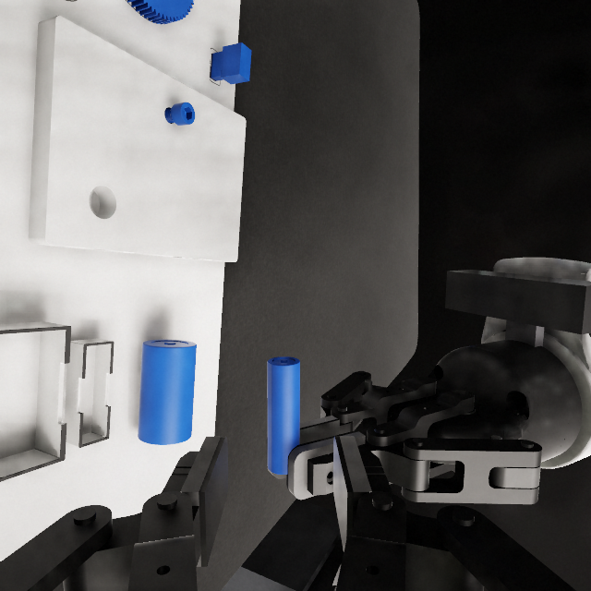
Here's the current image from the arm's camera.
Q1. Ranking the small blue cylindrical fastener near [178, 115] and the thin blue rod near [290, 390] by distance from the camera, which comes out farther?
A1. I think the small blue cylindrical fastener.

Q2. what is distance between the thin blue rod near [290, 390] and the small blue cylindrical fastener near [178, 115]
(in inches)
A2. approx 6.8 inches

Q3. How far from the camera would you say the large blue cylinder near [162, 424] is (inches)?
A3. I'd estimate 11.0 inches.

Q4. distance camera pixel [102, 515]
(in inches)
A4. Roughly 4.5 inches.

